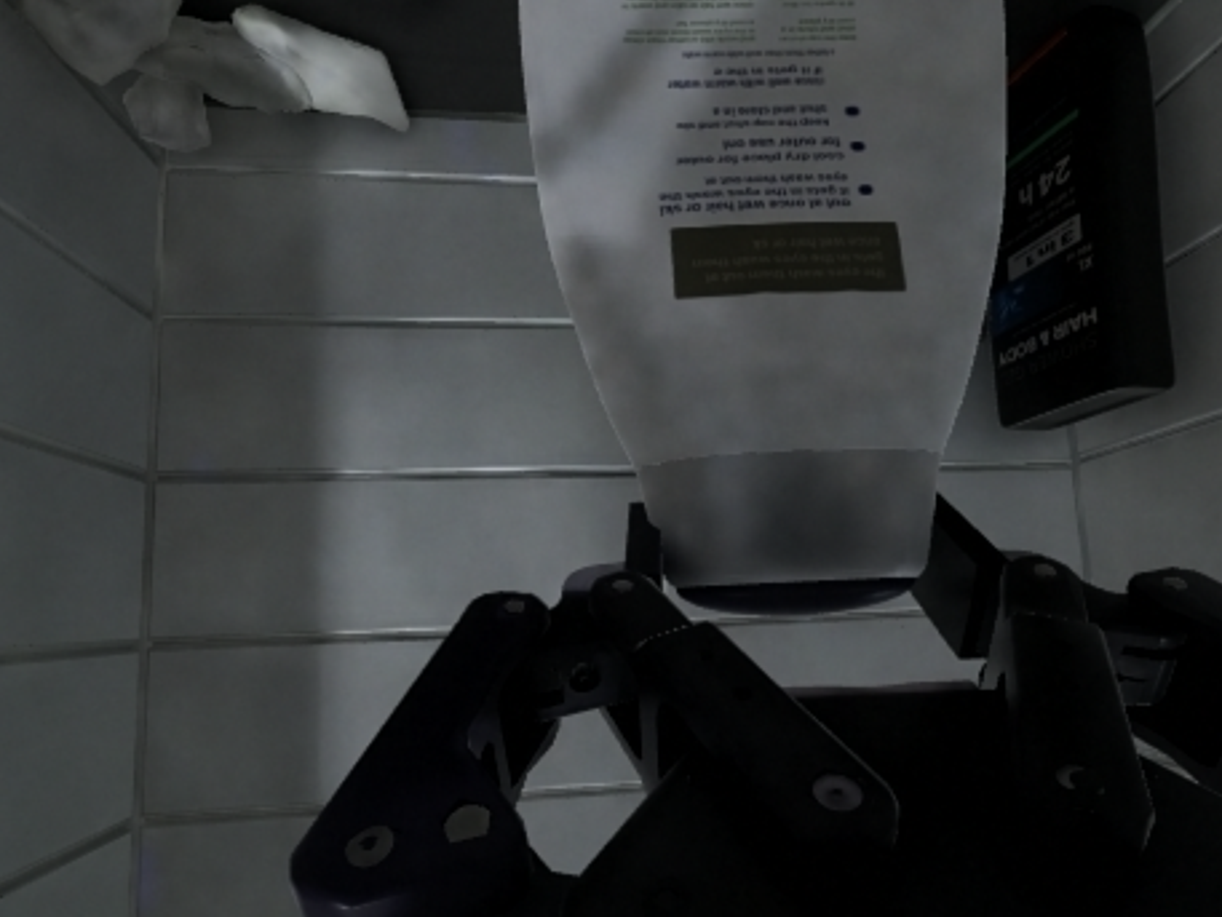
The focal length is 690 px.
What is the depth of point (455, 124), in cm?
34.6
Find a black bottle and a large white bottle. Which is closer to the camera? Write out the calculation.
Black bottle: pixel (1065, 153), depth ≈ 29.9 cm
Large white bottle: pixel (779, 308), depth ≈ 13.7 cm
Depths: 13.7 < 29.9
Answer: large white bottle
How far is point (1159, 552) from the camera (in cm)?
31.7
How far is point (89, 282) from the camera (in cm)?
27.4
